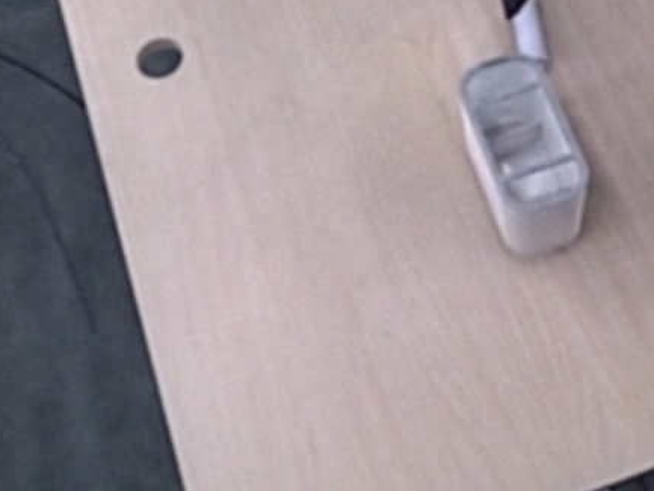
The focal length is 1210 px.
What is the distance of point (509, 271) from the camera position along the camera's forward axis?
1.100m

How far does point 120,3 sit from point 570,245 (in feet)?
1.768

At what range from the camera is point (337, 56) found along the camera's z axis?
1.213 m

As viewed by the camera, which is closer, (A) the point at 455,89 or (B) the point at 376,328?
(B) the point at 376,328

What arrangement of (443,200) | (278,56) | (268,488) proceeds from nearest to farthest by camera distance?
1. (268,488)
2. (443,200)
3. (278,56)

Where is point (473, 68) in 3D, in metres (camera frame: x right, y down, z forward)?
(0.130, -0.156, 1.057)

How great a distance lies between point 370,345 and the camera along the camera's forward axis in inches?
43.00

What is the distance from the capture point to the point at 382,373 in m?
1.081

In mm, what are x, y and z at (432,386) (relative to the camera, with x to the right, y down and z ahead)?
(93, 122, 1070)

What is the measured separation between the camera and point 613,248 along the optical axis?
109.4 cm

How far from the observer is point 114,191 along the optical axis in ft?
3.899

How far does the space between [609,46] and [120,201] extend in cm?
50.4

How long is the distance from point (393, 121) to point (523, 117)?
4.99 inches

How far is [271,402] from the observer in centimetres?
108.6

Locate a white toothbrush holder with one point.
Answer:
(546, 151)

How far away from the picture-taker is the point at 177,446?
108.3 cm

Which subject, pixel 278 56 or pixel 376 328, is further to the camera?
pixel 278 56

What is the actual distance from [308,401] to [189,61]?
1.244 feet
